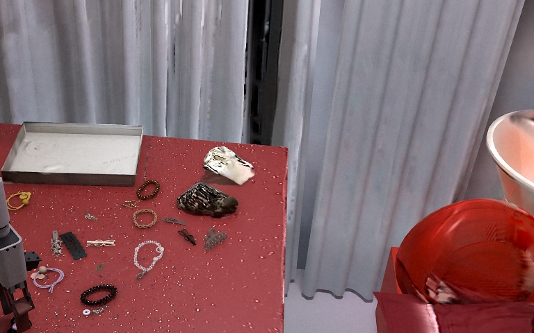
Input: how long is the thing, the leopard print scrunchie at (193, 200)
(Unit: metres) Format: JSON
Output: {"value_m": 0.12}
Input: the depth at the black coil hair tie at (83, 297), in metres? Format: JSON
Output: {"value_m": 1.22}
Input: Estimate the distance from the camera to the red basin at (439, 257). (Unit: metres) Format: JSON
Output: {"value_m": 1.58}
